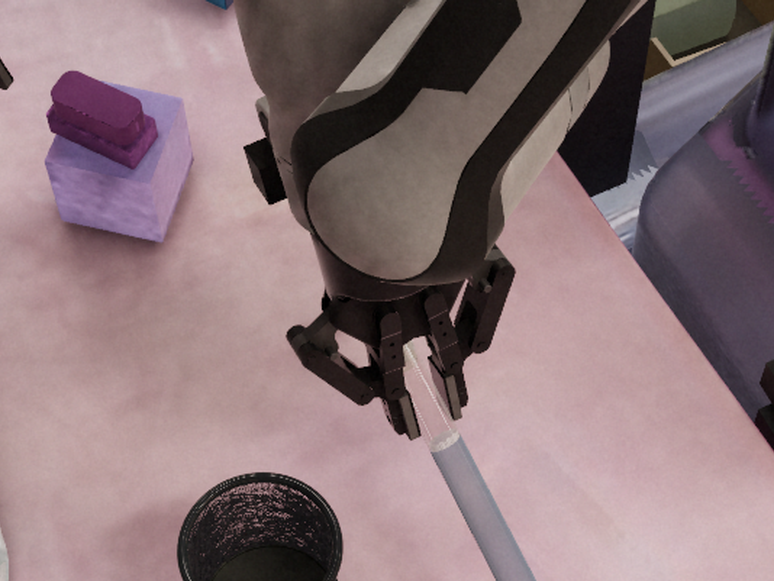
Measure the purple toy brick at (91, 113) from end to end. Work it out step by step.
Actual span ≈ 6.9 cm
Edges: (51, 94), (153, 142)
Span in the image = sqrt((153 - 51)^2 + (142 - 94)^2) = 113 px
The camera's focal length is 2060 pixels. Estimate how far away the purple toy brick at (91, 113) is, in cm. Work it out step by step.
Depth = focal length * actual span / span in the image = 2060 * 6.9 / 113 = 125.8 cm
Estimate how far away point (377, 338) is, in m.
1.123
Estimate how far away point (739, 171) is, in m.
1.546
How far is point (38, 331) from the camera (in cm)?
130.5
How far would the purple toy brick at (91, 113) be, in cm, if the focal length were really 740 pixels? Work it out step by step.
Depth = focal length * actual span / span in the image = 740 * 6.9 / 113 = 45.2 cm
